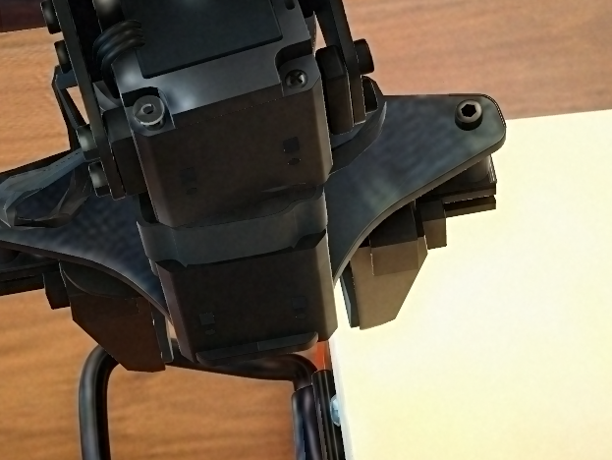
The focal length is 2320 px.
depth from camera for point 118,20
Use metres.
0.347 metres.
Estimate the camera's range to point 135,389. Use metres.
0.625 metres.
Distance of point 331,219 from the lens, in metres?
0.418 metres.
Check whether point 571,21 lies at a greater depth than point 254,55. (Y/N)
Y.
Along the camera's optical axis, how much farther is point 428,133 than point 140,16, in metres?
0.079 metres.
